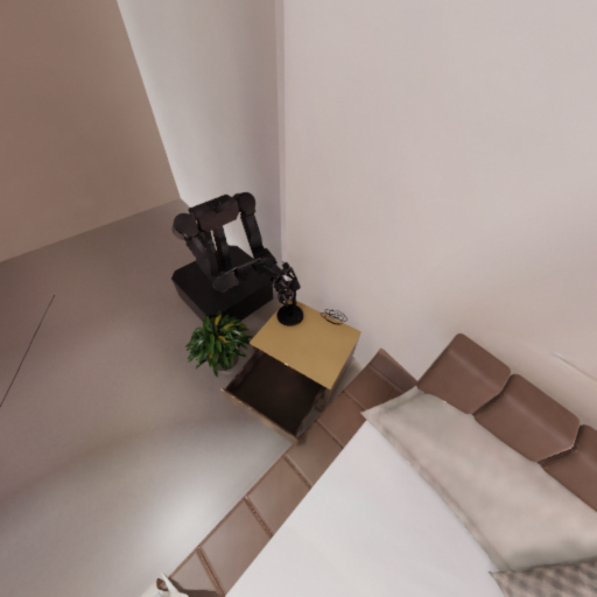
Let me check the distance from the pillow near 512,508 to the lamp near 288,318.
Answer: Approximately 3.8 ft
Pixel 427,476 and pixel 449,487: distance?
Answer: Approximately 0.3 ft
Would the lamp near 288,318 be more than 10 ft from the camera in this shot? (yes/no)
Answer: No
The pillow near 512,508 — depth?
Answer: Approximately 2.7 ft
